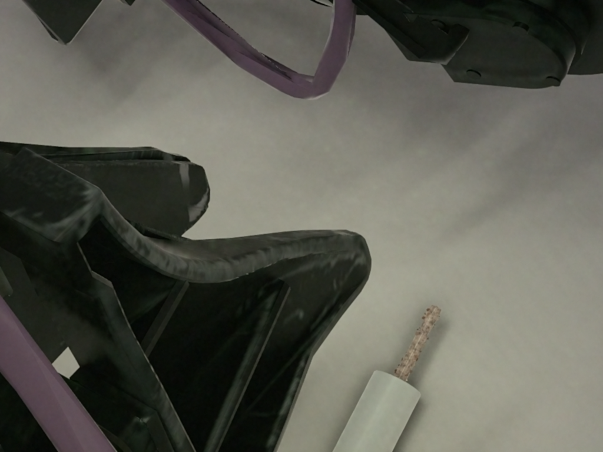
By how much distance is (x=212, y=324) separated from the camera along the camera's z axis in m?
0.343

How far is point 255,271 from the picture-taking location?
34.8cm

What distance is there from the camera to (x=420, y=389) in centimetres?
47.9

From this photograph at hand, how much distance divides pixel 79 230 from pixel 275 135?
0.899 ft

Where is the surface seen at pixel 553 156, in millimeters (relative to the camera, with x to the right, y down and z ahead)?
(75, -21, 499)

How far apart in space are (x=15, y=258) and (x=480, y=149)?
188 mm

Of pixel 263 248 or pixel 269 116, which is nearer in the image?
pixel 263 248

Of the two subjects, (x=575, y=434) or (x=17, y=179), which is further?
(x=575, y=434)

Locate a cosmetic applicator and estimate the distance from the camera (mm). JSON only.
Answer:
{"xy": [378, 411], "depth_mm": 463}

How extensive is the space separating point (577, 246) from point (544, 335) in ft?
0.094

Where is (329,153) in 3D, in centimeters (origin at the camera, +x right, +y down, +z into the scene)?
(0.9, -2.3, 53.2)

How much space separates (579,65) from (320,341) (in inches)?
3.96

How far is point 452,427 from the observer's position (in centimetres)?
46.9

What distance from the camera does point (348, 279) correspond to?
0.377 m

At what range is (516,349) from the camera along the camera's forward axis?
0.473 metres

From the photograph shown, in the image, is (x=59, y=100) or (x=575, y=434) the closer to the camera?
(x=575, y=434)

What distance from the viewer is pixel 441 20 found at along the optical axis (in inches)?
15.42

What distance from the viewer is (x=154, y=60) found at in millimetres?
582
